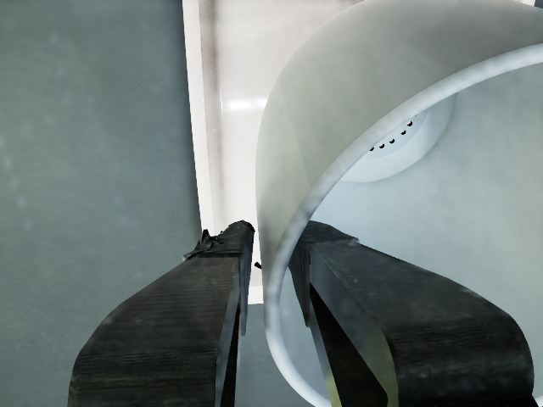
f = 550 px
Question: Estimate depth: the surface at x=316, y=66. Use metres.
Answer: 0.15 metres

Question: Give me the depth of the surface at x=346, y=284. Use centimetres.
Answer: 10 centimetres

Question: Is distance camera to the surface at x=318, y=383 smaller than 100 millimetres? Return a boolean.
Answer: false

